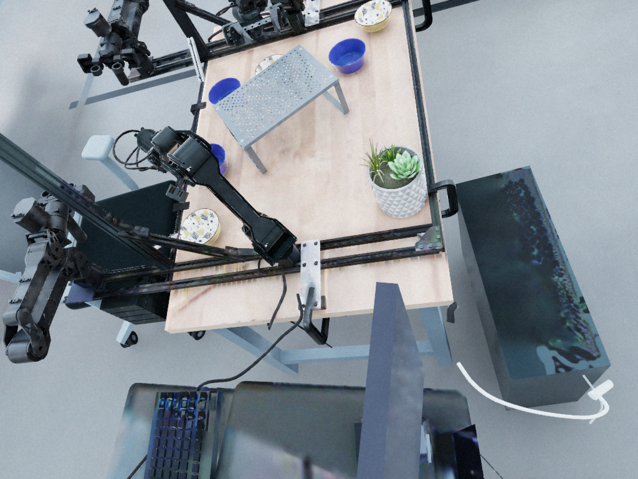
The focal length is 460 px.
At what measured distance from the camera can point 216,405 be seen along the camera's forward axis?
3.197 ft

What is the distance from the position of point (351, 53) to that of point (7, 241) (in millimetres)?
1388

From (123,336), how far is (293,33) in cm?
151.6

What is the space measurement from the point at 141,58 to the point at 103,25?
0.673 feet

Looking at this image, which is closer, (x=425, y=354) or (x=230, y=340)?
(x=230, y=340)

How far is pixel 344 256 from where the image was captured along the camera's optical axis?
45.05 inches

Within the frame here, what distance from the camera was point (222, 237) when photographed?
4.227 ft

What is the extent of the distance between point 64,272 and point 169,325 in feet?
1.017

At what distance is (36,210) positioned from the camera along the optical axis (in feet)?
3.790

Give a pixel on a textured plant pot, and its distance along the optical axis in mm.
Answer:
(398, 183), 1061 mm

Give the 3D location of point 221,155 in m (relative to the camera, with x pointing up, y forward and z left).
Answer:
(0.256, 1.406, 0.298)

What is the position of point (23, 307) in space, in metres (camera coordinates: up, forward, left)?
(-0.160, 1.088, 0.697)

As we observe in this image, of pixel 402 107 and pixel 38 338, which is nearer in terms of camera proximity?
pixel 38 338

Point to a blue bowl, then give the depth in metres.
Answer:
(351, 50), 1.467 metres

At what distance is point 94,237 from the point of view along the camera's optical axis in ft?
6.369

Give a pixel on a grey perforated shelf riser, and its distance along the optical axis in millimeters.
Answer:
(299,50), 1348 millimeters

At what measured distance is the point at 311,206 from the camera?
124.4 centimetres

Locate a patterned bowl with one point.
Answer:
[377, 19]

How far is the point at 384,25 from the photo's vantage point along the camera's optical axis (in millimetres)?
1443

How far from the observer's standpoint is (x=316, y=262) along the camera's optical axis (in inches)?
44.30

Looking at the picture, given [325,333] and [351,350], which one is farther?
[351,350]
